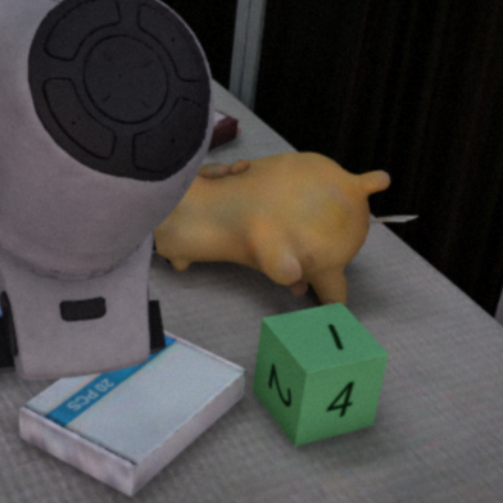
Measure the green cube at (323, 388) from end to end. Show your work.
Real size ~ 9.2 cm
Edge pixels: (308, 309), (333, 436)
Apparent size = sqrt((333 - 308)**2 + (436 - 309)**2) = 129 px
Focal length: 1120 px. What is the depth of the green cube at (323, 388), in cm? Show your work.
Distance = focal length * real size / apparent size = 1120 * 9.2 / 129 = 79.9 cm
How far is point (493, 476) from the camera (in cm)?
78.7
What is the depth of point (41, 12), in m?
0.40
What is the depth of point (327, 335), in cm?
77.7
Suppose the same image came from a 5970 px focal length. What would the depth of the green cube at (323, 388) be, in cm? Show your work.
Distance = focal length * real size / apparent size = 5970 * 9.2 / 129 = 425.8 cm
